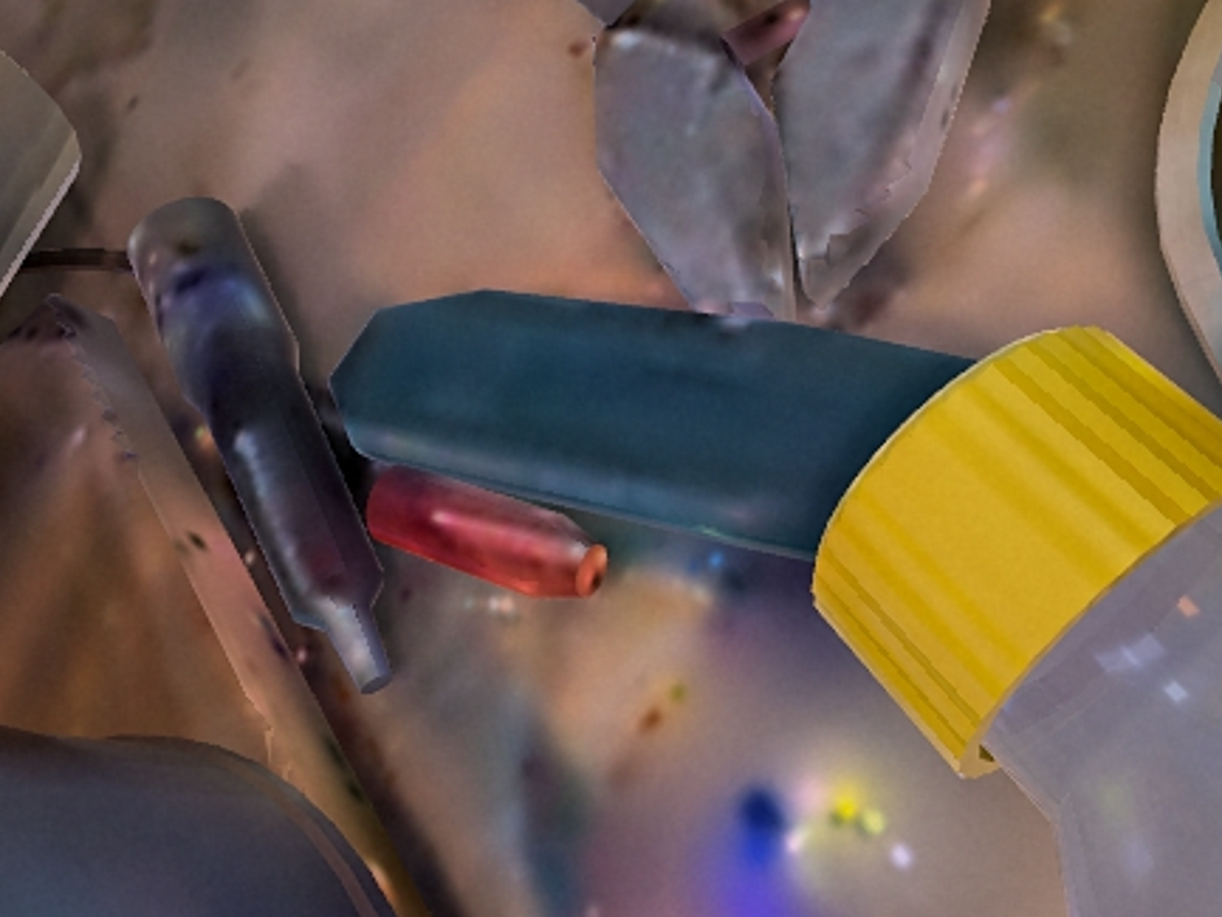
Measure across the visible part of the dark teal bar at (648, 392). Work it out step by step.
True span ≈ 2.4 cm
Endpoints: (623, 518), (666, 307)
Apparent span = sqrt((666 - 623)^2 + (518 - 307)^2) = 215 px
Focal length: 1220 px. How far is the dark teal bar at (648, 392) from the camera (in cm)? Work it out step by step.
Depth = focal length * true span / apparent span = 1220 * 2.4 / 215 = 13.6 cm
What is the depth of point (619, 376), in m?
0.14
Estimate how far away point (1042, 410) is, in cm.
8.1
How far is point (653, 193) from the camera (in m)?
0.15
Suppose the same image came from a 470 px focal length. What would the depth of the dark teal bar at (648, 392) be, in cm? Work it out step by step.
Depth = focal length * true span / apparent span = 470 * 2.4 / 215 = 5.2 cm
